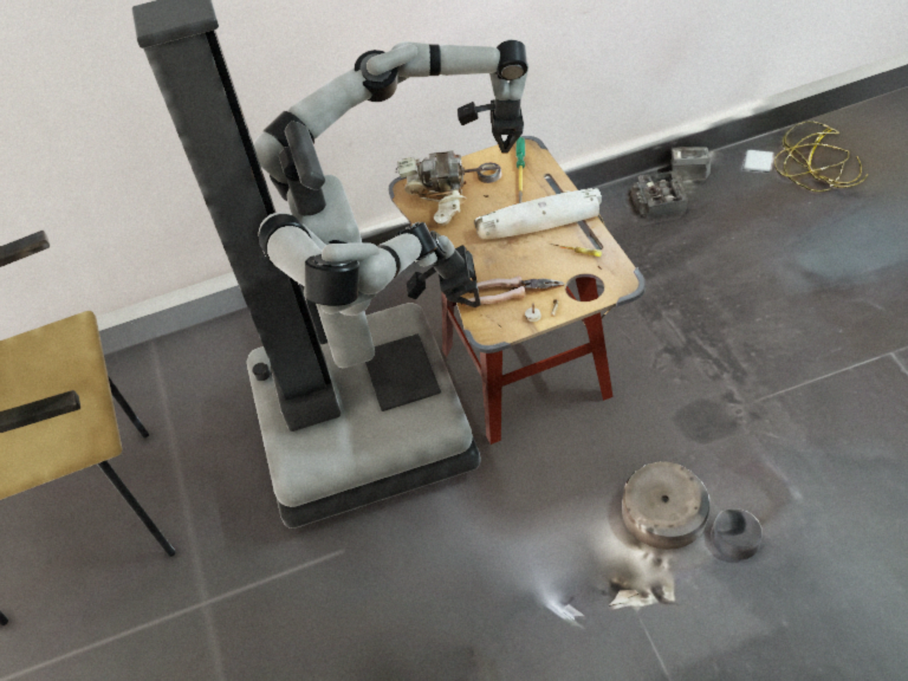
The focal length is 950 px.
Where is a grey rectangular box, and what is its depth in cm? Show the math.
Location: (699, 160)
Edge pixels: (671, 163), (710, 163)
Size in the image = 710 − 671 = 39 px
Physical size ≈ 11.7 cm
Distance from the camera = focal length × physical size / size in the image = 950 × 11.7 / 39 = 285.0 cm
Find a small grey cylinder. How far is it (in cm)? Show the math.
Location: (735, 526)
Edge pixels: (728, 557), (744, 510)
Size in the image = √((744 − 728)² + (557 − 510)²) = 50 px
Physical size ≈ 11.1 cm
Distance from the camera = focal length × physical size / size in the image = 950 × 11.1 / 50 = 210.9 cm
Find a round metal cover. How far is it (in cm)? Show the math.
Location: (655, 519)
Edge pixels: (621, 506), (710, 506)
Size in the image = 710 − 621 = 89 px
Physical size ≈ 19.7 cm
Distance from the camera = focal length × physical size / size in the image = 950 × 19.7 / 89 = 210.3 cm
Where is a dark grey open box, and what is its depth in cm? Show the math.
Location: (668, 199)
Edge pixels: (632, 198), (685, 189)
Size in the image = √((685 − 632)² + (198 − 189)²) = 54 px
Physical size ≈ 15.6 cm
Distance from the camera = focal length × physical size / size in the image = 950 × 15.6 / 54 = 274.4 cm
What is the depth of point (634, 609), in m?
2.069
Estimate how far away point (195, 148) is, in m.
1.654
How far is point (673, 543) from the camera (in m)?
2.127
